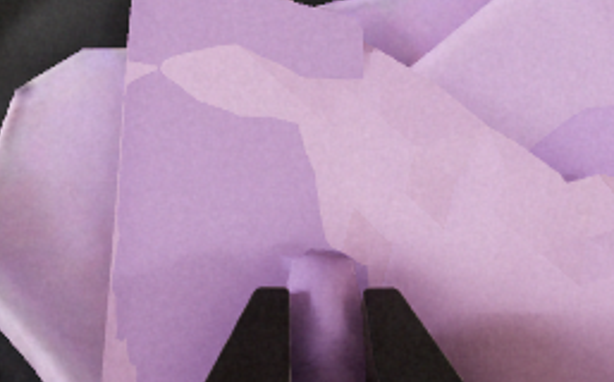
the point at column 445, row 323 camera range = 12.2 centimeters
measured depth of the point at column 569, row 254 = 12.4 centimeters
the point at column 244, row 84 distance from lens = 13.3 centimeters
